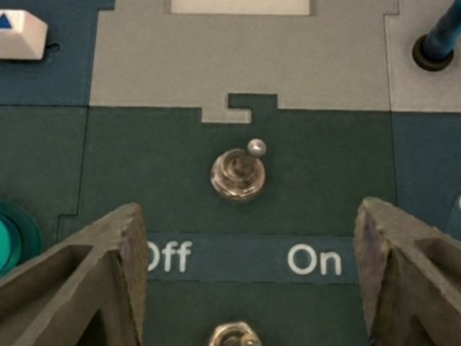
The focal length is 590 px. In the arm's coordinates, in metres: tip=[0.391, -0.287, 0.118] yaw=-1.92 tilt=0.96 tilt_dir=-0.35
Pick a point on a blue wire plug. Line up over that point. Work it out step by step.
Blue wire plug: at (448, 31)
Spot straight below the gripper: (244, 286)
Gap right in the image ≈ 0.064 m
Gap up in the image ≈ 0.076 m
Image right, in the arm's axes = (cos(yaw), sin(yaw)) = (cos(-1.92), sin(-1.92)) = (-0.342, -0.940)
Image up, in the arm's axes = (-sin(yaw), cos(yaw)) = (0.940, -0.342)
Move = gap right × image right + gap up × image up = 0.064 × (-0.342, -0.940) + 0.076 × (0.940, -0.342) = (0.050, -0.086) m
Target = tip + move = (0.391, -0.287) + (0.050, -0.086) = (0.441, -0.373) m
Length of the move = √(0.050² + (-0.086)²) = 0.099 m
Lined up before the move (within 0.02 m)? 0.099 ≥ 0.02, so no
